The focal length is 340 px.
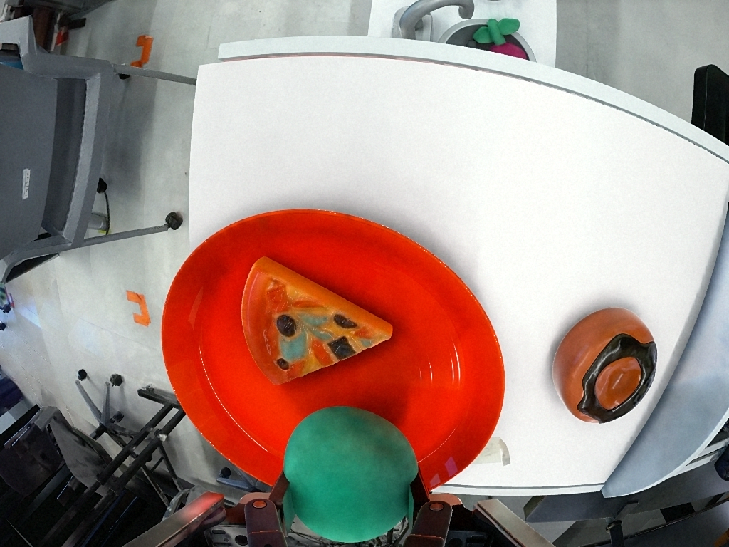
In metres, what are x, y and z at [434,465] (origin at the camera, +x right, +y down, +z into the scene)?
(0.041, 0.112, 0.173)

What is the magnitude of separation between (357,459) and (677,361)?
199mm

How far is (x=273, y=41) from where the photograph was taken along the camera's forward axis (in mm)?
124

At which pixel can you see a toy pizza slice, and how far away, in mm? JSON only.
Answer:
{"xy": [295, 338], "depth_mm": 147}

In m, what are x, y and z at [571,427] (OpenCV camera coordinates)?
(0.126, 0.094, 0.164)

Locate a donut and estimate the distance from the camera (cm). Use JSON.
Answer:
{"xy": [588, 361], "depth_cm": 12.5}

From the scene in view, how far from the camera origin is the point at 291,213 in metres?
0.128

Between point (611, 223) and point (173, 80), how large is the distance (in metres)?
1.005

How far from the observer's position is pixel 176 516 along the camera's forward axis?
79 millimetres

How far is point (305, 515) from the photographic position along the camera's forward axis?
115mm

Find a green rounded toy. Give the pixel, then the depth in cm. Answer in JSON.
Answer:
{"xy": [364, 463], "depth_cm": 11.8}

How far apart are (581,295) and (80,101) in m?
0.934

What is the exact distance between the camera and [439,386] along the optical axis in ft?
0.535

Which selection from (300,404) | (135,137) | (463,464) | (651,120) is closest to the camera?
(651,120)

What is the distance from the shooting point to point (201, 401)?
0.183 metres

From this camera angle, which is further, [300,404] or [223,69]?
[300,404]

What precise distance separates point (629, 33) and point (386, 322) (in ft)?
4.091

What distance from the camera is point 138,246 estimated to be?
3.745 feet

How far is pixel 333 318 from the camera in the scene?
0.143 m

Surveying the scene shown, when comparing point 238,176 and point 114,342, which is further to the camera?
point 114,342

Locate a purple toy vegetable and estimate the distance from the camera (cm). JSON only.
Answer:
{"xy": [487, 35], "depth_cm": 40.8}
